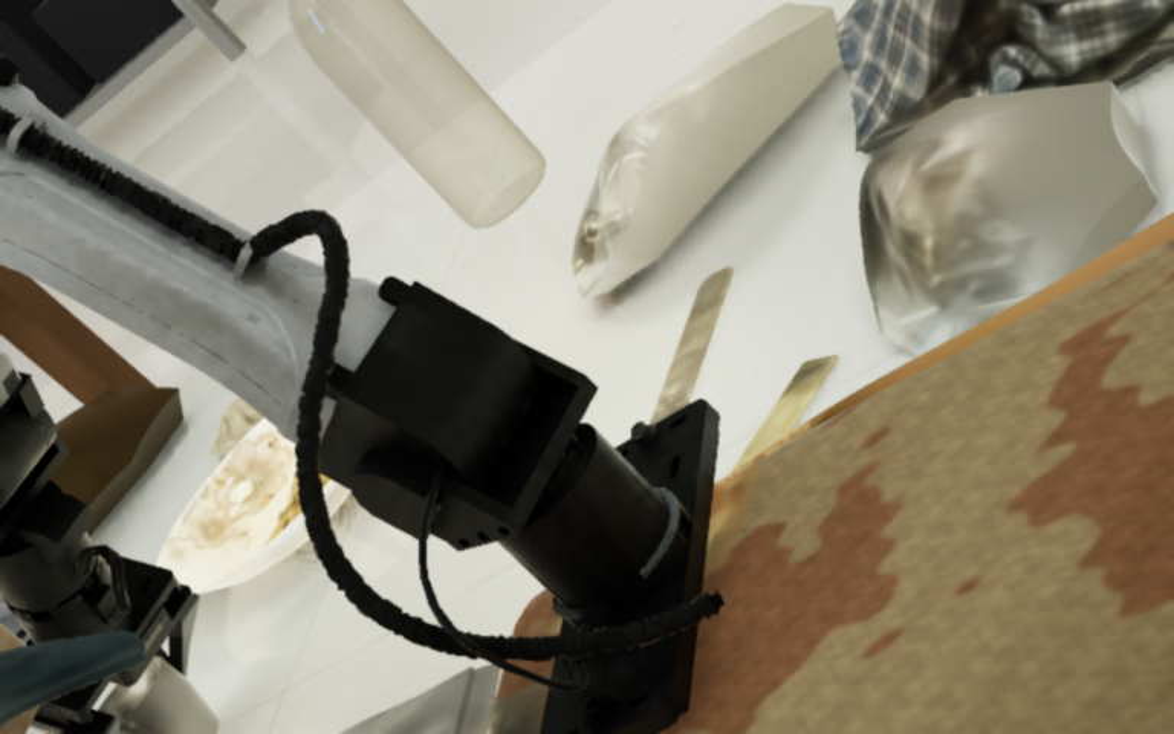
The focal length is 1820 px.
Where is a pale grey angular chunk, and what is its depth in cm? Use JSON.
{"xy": [775, 78], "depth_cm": 120.2}
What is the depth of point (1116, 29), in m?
0.942
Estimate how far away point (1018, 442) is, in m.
0.680
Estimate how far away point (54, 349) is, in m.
1.747
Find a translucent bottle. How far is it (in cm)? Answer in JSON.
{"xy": [500, 161], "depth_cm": 147.8}
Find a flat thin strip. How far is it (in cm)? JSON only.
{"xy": [696, 340], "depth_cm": 107.7}
